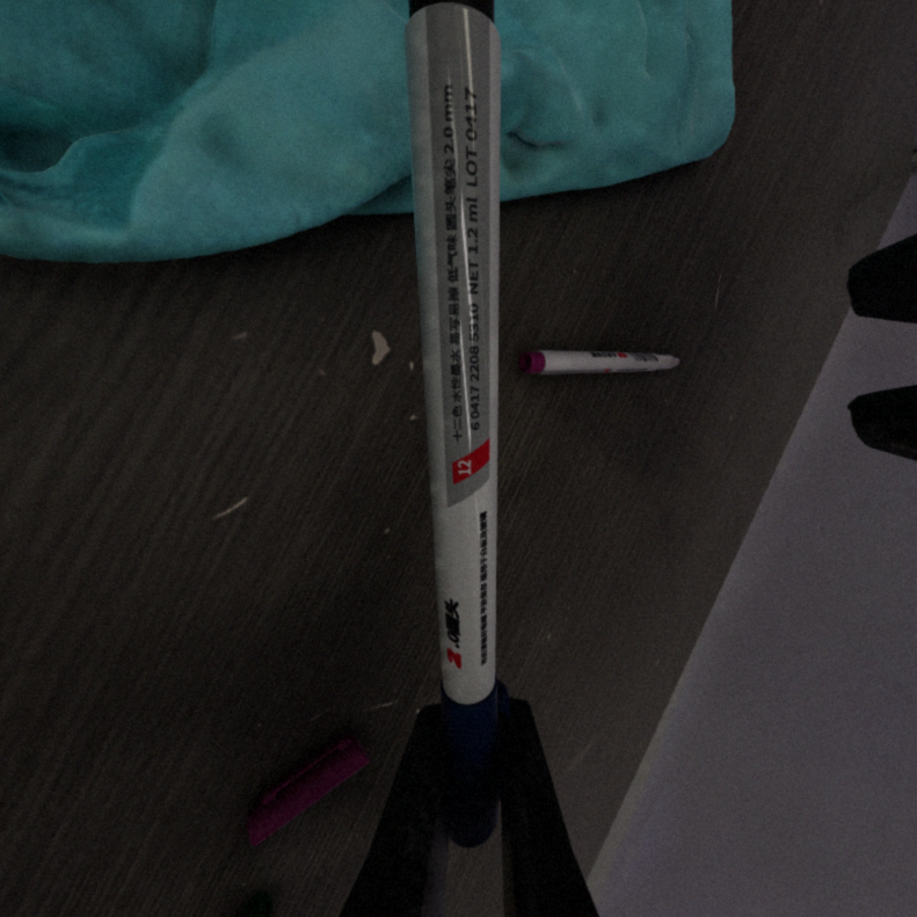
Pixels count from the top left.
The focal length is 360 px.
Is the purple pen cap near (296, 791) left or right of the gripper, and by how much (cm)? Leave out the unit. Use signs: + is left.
6.9
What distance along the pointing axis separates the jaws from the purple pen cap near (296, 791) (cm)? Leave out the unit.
3.4
